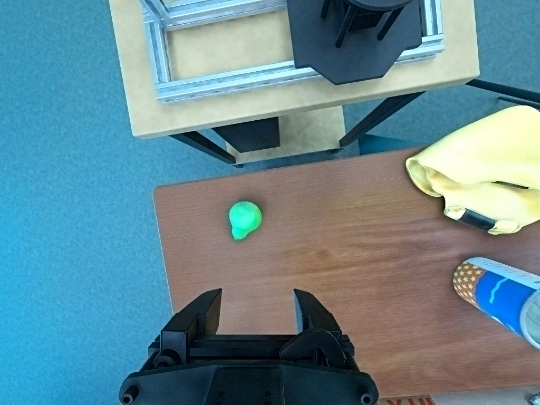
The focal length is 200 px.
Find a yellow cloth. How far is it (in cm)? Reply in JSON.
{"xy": [467, 163], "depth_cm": 23.0}
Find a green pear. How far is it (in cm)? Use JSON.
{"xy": [244, 220], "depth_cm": 23.6}
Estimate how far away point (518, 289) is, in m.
0.20
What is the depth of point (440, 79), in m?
0.27
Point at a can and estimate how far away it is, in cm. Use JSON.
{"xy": [495, 283], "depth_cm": 21.3}
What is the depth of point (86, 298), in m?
1.07
